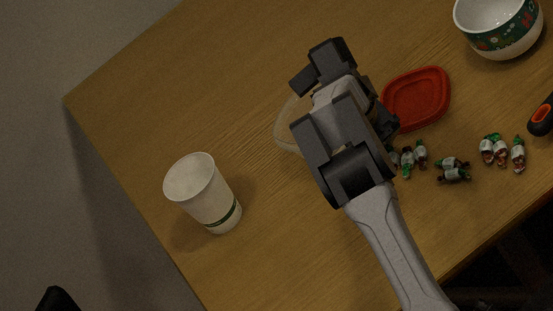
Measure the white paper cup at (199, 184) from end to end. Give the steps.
Real size ≈ 12.8 cm
Edges: (173, 164), (240, 216)
Apparent size = √((240 − 173)² + (216 − 164)²) = 85 px
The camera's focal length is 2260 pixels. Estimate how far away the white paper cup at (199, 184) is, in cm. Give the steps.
Depth = focal length × real size ÷ apparent size = 2260 × 12.8 ÷ 85 = 340.3 cm
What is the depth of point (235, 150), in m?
3.519
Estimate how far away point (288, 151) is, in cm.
345.8
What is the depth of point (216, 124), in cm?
357.9
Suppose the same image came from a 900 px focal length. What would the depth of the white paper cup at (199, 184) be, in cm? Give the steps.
Depth = focal length × real size ÷ apparent size = 900 × 12.8 ÷ 85 = 135.5 cm
